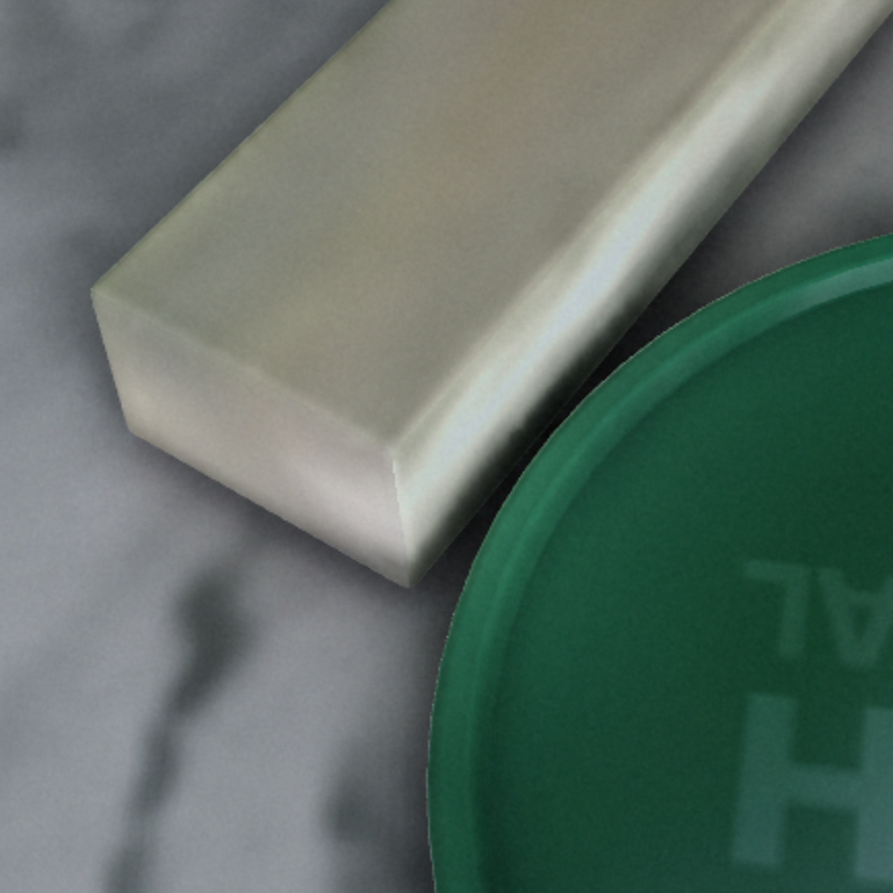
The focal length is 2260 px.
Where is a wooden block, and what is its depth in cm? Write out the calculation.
Position in the image: (472, 235)
Opposite edges: (391, 0), (693, 251)
Span in pixels = √((693 - 391)² + (251 - 0)²) = 393 px
Actual span ≈ 2.8 cm
Depth = focal length · actual span / span in pixels = 2260 · 2.8 / 393 = 16.1 cm
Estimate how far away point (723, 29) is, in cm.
16.0
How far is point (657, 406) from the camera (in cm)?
15.1
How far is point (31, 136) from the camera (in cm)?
17.9
